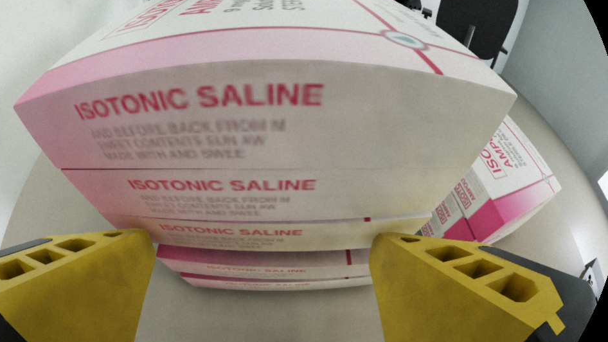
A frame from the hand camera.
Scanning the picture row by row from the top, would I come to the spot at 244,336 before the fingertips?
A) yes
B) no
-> B
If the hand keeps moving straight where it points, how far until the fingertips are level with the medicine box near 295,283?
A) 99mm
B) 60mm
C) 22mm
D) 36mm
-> C
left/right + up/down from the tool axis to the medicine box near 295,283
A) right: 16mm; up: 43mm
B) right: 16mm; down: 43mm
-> B
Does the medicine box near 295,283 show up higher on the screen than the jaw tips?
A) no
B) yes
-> A
